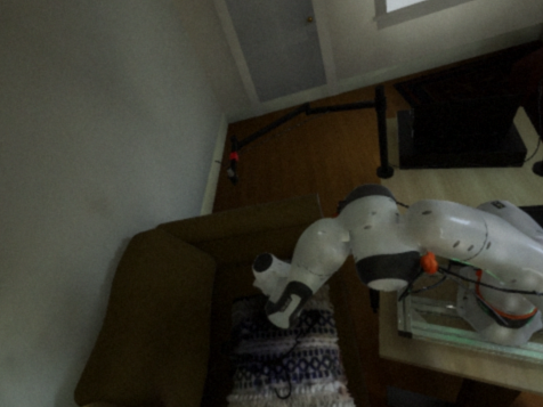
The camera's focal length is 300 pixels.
point column 369, row 180 / the patterned woven furnishing at pixel column 314, row 374 distance	1.65 m
camera proximity the patterned woven furnishing at pixel column 314, row 374 vs point column 518, row 339	point column 518, row 339
point column 370, row 202 distance to camera	0.63 m
depth reading for point column 319, row 149	2.85 m
deeper object, point column 317, row 299 vs point column 369, row 180	point column 369, row 180
point column 324, row 170 depth	2.64 m
